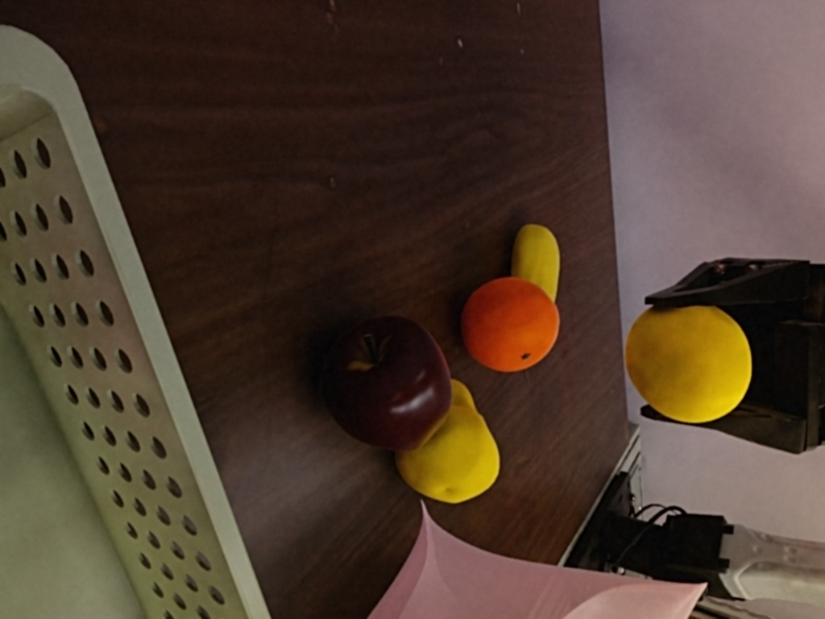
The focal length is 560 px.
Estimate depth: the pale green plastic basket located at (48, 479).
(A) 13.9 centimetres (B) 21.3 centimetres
(B)
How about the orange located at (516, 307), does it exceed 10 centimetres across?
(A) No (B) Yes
(A)
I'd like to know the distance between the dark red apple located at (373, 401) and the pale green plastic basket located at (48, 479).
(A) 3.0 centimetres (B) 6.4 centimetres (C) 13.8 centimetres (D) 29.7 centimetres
(C)
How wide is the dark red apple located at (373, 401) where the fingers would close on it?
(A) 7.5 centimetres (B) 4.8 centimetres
(A)
